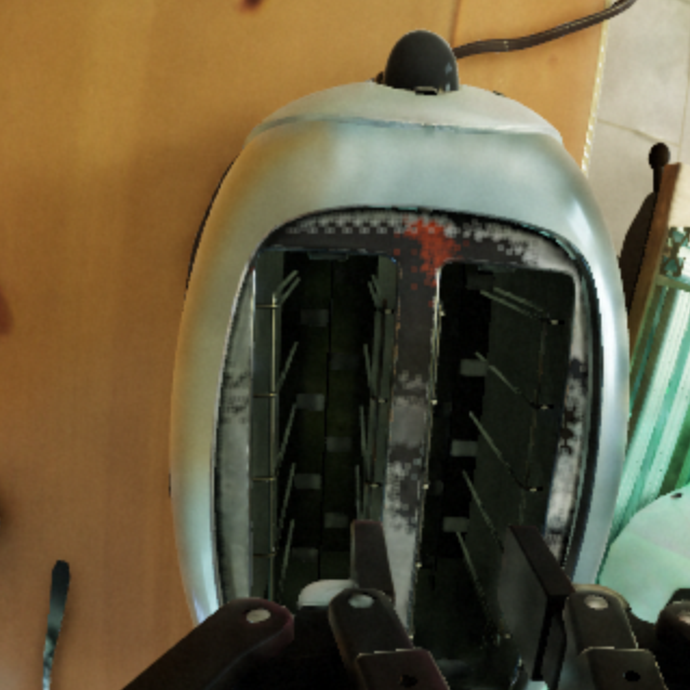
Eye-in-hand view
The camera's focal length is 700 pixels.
The distance from the camera to pixel <63, 124> is 353 mm.
The actual distance between pixel <377, 598> and pixel <182, 520> is close to 99 mm.
The actual distance between pixel <580, 645> and pixel <282, 65> is close to 323 mm.
Pixel <249, 654> lies at a distance from pixel <63, 124> of about 335 mm.
The range from the camera to pixel <580, 645> is 105 mm.
From the viewpoint, pixel <282, 65> is farther than pixel <249, 654> by approximately 248 mm.
